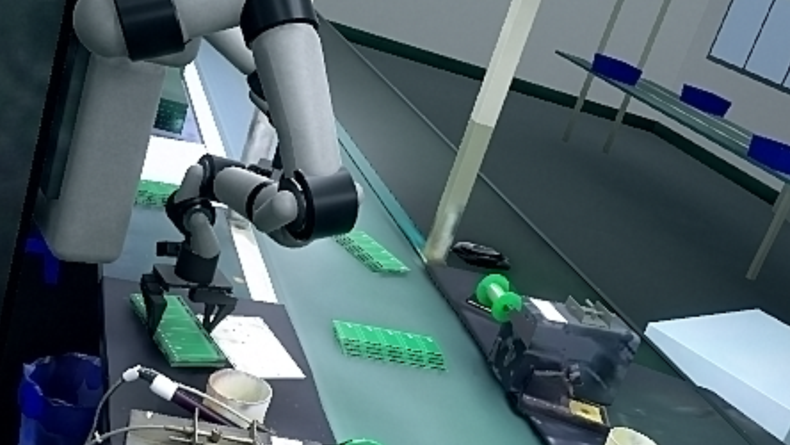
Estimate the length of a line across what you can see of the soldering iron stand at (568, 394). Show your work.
Actual span ≈ 9.9 cm
Endpoints: (560, 421), (578, 366)
Span in the image = √((578 − 560)² + (421 − 366)²) = 58 px
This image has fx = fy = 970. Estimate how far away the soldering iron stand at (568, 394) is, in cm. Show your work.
Distance from the camera = focal length × actual span ÷ span in the image = 970 × 9.9 ÷ 58 = 165.6 cm
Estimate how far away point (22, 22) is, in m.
1.123
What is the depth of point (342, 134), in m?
3.019
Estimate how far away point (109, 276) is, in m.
1.572
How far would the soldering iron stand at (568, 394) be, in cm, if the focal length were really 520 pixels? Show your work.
Distance from the camera = focal length × actual span ÷ span in the image = 520 × 9.9 ÷ 58 = 88.8 cm
